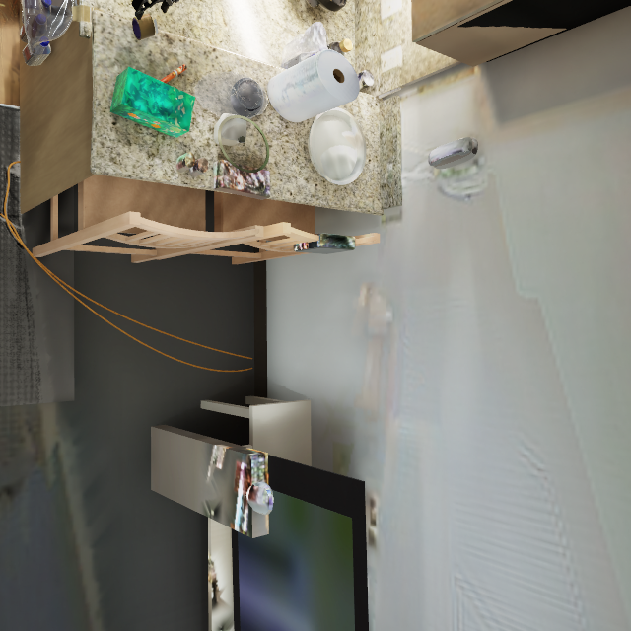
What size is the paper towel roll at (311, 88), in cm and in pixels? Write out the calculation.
Physical size ≈ 31.6 cm
Opposite edges: (274, 107), (353, 68)
Size in pixels = √((353 − 274)² + (107 − 68)²) = 88 px
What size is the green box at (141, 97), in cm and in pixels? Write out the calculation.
Physical size ≈ 23.7 cm
Opposite edges: (114, 87), (191, 118)
Size in pixels = √((191 − 114)² + (118 − 87)²) = 83 px
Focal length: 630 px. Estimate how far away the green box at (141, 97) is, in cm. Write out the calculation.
Depth = focal length × physical size ÷ size in pixels = 630 × 23.7 ÷ 83 = 179.9 cm
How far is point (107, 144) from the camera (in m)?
1.880
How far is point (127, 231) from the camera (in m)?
2.239
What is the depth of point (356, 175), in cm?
245.5
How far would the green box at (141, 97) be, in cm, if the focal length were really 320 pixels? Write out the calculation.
Depth = focal length × physical size ÷ size in pixels = 320 × 23.7 ÷ 83 = 91.4 cm
